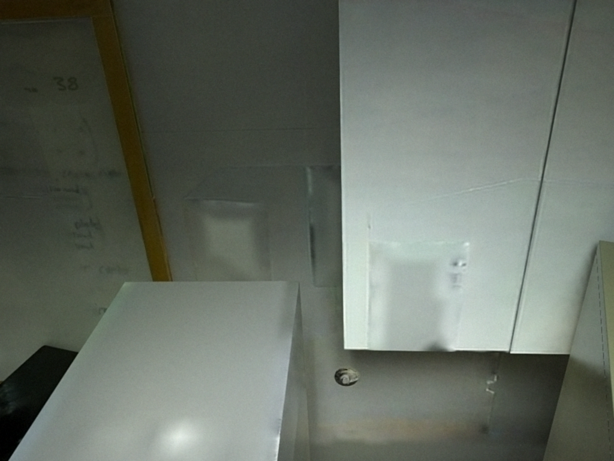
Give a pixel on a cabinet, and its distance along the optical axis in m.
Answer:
(470,195), 0.997 m

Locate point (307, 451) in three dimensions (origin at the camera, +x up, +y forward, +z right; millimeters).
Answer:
(-534, 1245, 1)

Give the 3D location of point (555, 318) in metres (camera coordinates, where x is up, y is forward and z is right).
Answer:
(-0.192, 1.123, 0.542)

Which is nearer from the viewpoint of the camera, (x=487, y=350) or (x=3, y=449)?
(x=487, y=350)

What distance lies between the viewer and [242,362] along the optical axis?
86.9cm

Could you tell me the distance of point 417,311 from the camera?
44.86 inches

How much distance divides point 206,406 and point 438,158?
596 millimetres

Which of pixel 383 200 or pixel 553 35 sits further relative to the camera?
pixel 383 200

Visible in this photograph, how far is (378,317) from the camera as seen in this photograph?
1.156 meters

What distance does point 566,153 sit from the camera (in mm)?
944

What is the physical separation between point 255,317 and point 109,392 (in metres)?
0.283

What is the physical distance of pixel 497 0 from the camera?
0.830 meters

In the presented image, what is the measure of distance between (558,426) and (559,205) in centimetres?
48.9

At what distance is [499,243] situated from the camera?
1.043m

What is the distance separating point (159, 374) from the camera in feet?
2.798

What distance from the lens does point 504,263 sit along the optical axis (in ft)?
3.495

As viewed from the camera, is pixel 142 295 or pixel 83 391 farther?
pixel 142 295

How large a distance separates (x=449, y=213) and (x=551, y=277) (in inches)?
10.59
